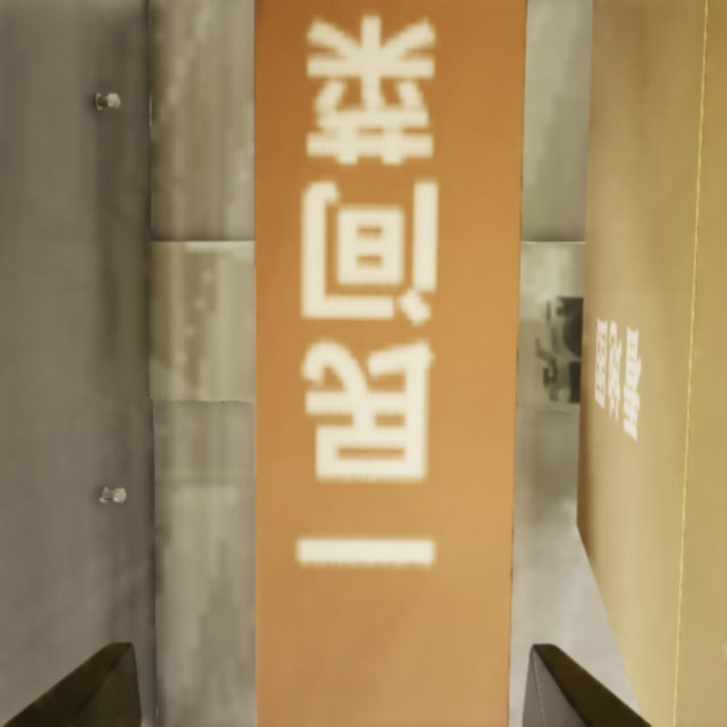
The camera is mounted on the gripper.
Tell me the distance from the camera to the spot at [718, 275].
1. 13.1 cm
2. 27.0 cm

1

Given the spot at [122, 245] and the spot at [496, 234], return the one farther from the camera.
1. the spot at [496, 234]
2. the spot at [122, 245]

2

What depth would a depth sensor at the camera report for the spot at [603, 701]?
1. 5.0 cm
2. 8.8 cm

2

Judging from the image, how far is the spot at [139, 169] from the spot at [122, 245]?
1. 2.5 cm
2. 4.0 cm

2

